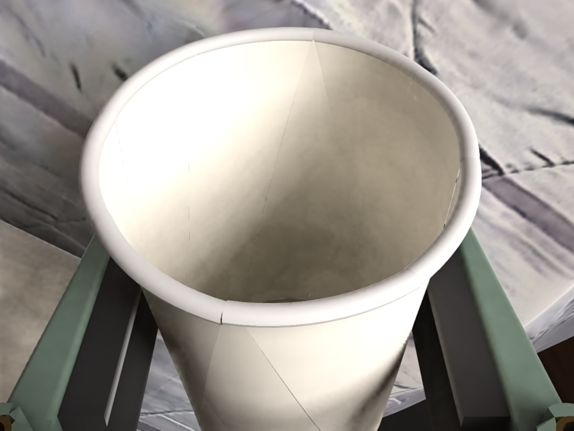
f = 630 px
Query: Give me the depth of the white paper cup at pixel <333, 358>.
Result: Approx. 99 mm.
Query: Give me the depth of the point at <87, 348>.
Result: Approx. 112 mm.
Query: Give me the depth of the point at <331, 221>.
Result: Approx. 161 mm.
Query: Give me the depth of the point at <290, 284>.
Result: Approx. 180 mm.
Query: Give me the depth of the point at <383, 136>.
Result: Approx. 135 mm.
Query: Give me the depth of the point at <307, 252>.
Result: Approx. 171 mm.
